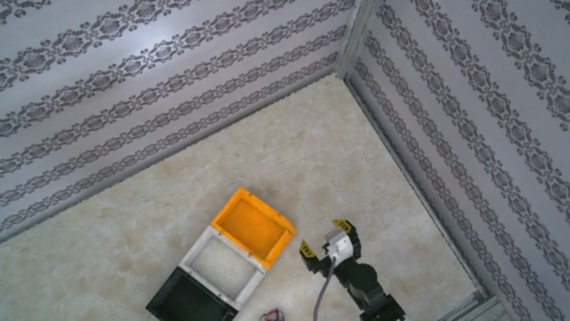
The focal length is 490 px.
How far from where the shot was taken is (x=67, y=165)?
1071mm

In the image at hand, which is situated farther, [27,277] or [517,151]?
[27,277]

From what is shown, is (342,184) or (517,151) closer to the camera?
(517,151)

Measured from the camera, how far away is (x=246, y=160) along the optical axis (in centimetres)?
131.4

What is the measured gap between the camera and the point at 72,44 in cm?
72.5

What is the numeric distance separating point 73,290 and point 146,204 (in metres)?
0.27

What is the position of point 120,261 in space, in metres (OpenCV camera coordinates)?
(-0.414, 0.255, 1.226)

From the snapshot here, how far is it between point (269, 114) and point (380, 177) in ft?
1.14

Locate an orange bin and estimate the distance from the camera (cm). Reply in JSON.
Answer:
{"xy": [265, 238], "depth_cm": 125.7}

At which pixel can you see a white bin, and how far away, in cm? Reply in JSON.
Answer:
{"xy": [213, 271], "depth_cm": 122.9}

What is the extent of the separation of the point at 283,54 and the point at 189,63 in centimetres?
27.3

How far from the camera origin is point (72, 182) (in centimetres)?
116.0

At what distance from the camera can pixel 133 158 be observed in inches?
48.27

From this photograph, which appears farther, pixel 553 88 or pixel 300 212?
pixel 300 212

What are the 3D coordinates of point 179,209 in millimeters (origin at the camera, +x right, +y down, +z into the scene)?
(-276, 129, 1269)

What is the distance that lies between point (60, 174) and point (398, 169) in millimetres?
849

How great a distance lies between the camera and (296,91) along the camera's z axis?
1396 millimetres

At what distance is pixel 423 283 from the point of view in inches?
49.24

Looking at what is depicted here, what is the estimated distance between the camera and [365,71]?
1314 millimetres
